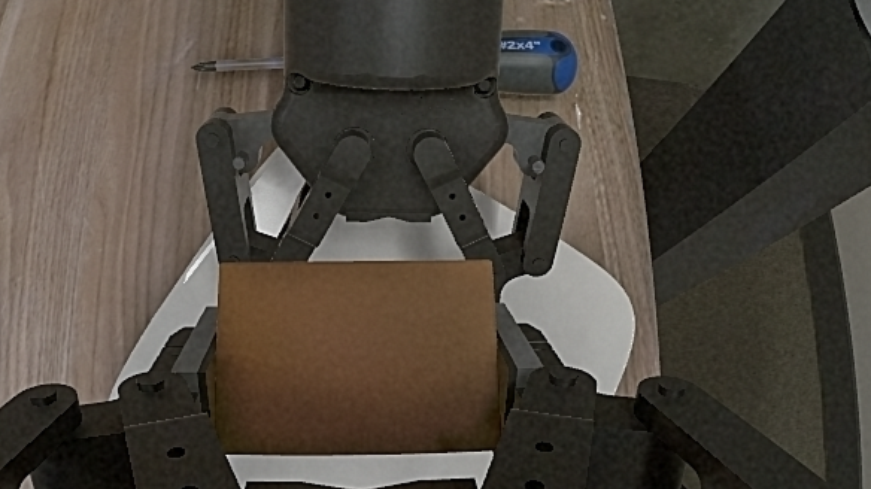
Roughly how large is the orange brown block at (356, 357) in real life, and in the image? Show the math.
True size ≈ 5.4 cm
Edge pixels: (216, 359), (497, 356)
Size in the image = sqrt((497 - 216)^2 + (359 - 356)^2) = 281 px
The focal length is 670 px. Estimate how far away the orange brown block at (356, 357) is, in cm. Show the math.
Depth = focal length * true size / size in the image = 670 * 5.4 / 281 = 12.9 cm
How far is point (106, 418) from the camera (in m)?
0.107
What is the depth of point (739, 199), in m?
0.615
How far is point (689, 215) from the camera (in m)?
0.726
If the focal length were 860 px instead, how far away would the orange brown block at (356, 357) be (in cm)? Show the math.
Depth = focal length * true size / size in the image = 860 * 5.4 / 281 = 16.5 cm
